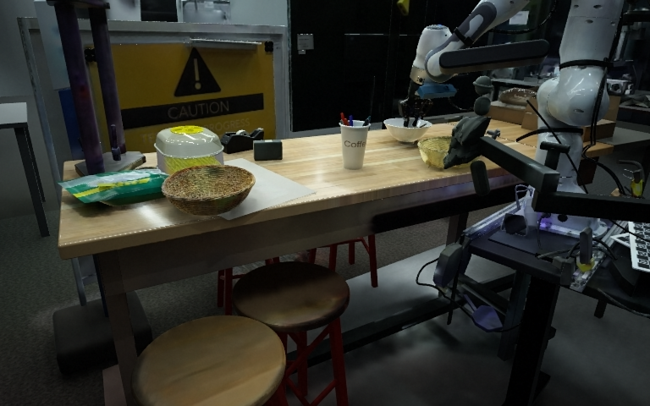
### depth check: the green packet at pixel (150, 181) beyond the dark box at pixel (271, 150)? Answer yes or no.
No.

### I want to know how far the wicker basket at pixel (218, 177) is from the camera.
Approximately 1.07 m.

### Which of the two, pixel (586, 183) or the wooden stool at pixel (301, 297), is further from the camera?
It would be pixel (586, 183).

